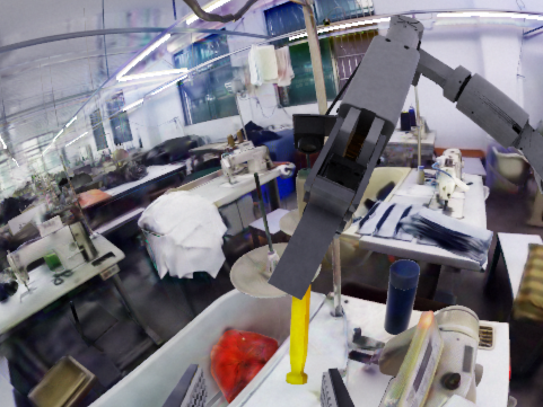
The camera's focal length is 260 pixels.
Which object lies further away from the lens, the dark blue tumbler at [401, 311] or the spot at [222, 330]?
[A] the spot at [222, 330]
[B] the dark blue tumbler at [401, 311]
A
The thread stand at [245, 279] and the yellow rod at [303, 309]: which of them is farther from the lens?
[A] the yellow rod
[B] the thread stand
B
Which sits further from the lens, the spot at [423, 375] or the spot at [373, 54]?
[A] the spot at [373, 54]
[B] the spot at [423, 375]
B
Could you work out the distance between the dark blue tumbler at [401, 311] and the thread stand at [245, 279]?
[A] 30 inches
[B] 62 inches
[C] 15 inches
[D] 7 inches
C
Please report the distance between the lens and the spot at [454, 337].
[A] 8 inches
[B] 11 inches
B
